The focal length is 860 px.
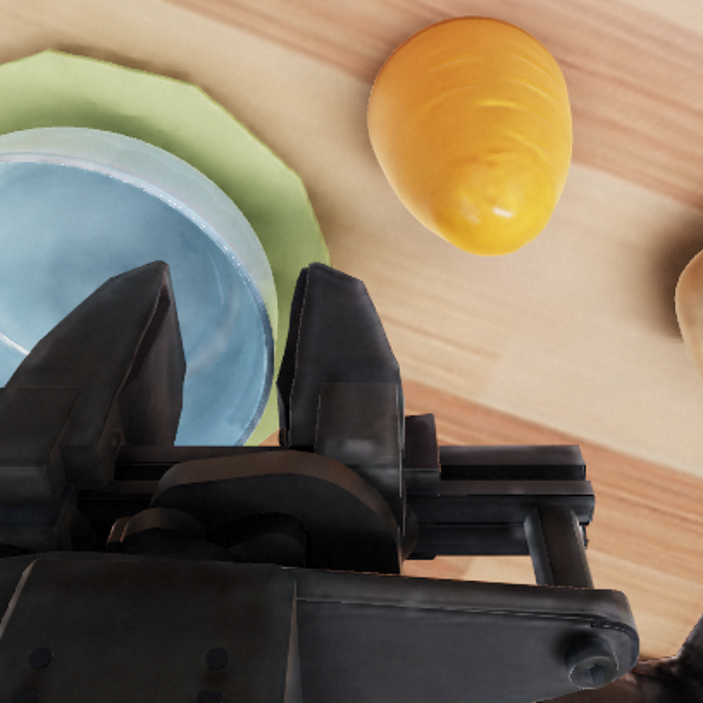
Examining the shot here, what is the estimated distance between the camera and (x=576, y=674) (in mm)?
95

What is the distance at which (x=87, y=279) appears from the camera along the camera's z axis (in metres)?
0.172

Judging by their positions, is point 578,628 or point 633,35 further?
point 633,35

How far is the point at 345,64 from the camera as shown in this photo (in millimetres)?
154

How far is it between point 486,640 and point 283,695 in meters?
0.025

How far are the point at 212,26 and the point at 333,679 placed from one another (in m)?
0.109

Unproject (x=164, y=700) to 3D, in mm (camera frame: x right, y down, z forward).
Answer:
(-16, 30, 80)

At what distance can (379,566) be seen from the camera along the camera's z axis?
0.340 ft

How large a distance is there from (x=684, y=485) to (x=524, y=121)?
0.383ft

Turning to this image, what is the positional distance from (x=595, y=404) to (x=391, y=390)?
95 millimetres

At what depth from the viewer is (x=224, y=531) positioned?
0.102 meters

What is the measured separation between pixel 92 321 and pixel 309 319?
0.105 feet

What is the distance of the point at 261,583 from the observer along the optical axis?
9.0 centimetres

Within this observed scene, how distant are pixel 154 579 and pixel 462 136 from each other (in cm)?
7.2

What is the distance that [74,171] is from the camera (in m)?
0.159

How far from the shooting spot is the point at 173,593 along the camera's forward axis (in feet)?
0.292

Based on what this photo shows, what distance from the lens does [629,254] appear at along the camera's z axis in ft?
0.569

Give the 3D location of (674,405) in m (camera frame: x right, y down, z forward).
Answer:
(0.072, 0.011, 0.194)

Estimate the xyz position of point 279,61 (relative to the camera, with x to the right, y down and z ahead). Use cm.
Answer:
(-1.3, -5.4, 15.3)
